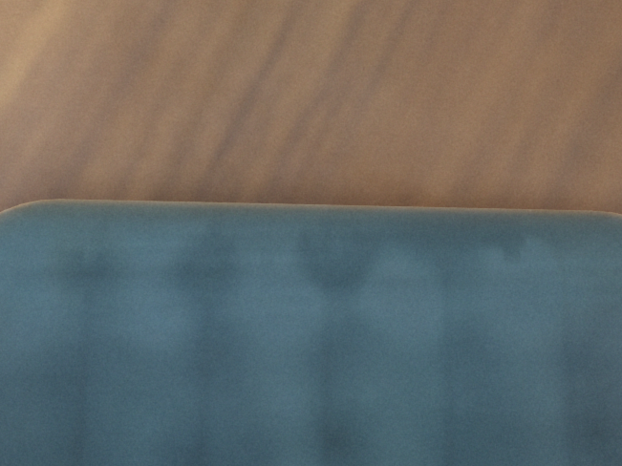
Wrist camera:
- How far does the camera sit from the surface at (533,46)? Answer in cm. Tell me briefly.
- Approximately 11.5 centimetres.
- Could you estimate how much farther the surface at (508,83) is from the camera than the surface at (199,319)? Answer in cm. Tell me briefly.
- Close to 5.3 centimetres.
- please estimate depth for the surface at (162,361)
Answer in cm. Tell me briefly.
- That's 6.1 centimetres.
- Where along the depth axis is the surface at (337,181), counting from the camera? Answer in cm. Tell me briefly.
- Around 11.2 centimetres.
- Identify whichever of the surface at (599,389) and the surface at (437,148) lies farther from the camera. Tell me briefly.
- The surface at (437,148) is deeper.
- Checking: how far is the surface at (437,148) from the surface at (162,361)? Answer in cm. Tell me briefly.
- Looks like 6.4 centimetres.
